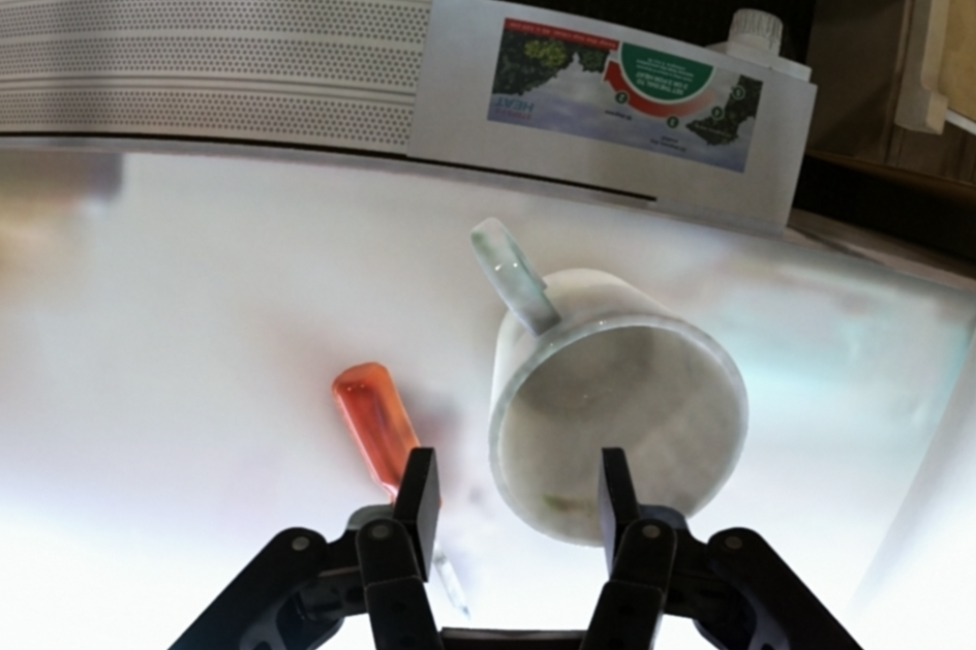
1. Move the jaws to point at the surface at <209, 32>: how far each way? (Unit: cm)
22.6 left, 18.0 up
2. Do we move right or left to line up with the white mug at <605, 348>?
right
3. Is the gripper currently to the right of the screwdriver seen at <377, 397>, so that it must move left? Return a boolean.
True
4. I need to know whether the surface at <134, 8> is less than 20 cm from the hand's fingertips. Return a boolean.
False
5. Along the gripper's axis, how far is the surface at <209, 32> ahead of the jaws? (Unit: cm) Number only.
25.3
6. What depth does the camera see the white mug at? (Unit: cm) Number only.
30.2
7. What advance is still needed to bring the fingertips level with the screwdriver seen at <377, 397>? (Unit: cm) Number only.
9.2
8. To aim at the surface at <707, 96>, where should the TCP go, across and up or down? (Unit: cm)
13.5 right, 12.2 up
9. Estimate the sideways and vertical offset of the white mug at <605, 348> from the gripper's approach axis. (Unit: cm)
4.1 right, 1.1 down
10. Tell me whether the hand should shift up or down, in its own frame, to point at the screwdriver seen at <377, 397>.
down
